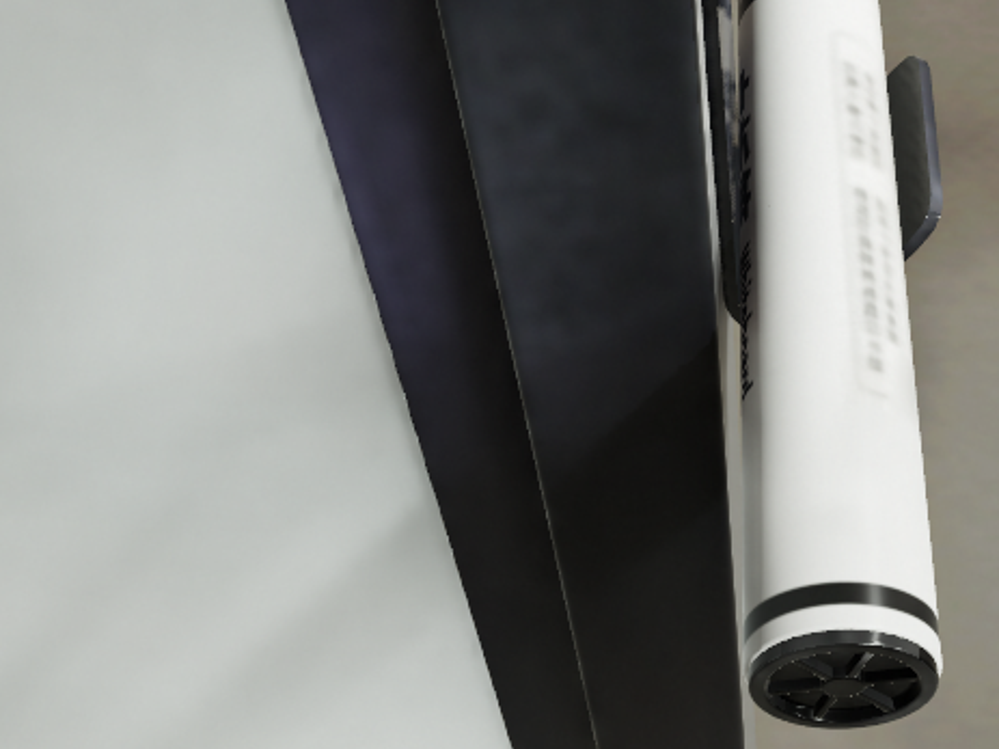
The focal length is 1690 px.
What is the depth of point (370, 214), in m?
0.16
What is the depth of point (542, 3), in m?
0.13
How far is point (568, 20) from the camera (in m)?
0.13
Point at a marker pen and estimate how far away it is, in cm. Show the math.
Location: (803, 242)
Edge pixels: (740, 272), (901, 257)
Size in the image = √((901 - 740)² + (272 - 257)²) = 162 px
Physical size ≈ 1.5 cm
Depth = focal length × physical size / size in the image = 1690 × 1.5 / 162 = 15.6 cm
